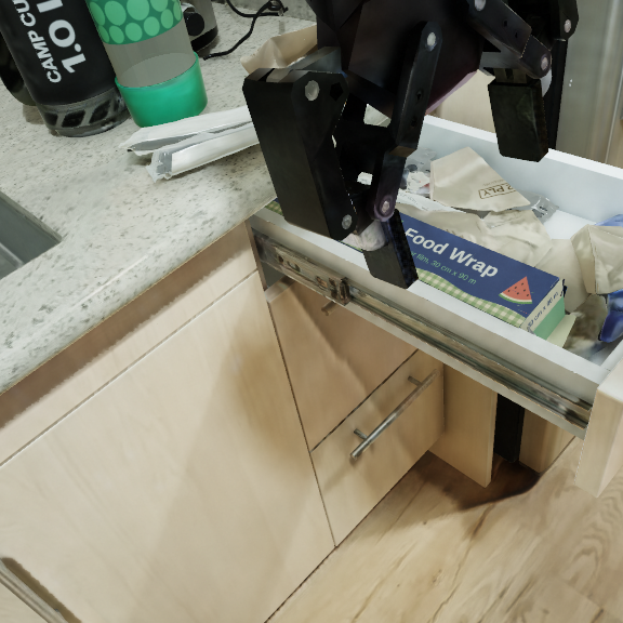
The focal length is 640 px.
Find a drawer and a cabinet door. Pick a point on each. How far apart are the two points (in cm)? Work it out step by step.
Drawer: at (400, 407), depth: about 97.4 cm
Cabinet door: at (219, 498), depth: about 79.9 cm
Difference in the image plane: about 27.6 cm
Depth difference = 97.4 - 79.9 = 17.5 cm
Total distance = sqrt(difference in the image plane^2 + depth difference^2) = sqrt(27.6^2 + 17.5^2) = 32.7 cm
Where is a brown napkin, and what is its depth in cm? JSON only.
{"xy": [471, 190], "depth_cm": 68.1}
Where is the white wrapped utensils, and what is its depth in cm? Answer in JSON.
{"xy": [230, 120], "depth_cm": 60.4}
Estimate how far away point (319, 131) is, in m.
0.20
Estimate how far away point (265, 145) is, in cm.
22.2
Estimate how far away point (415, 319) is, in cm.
55.3
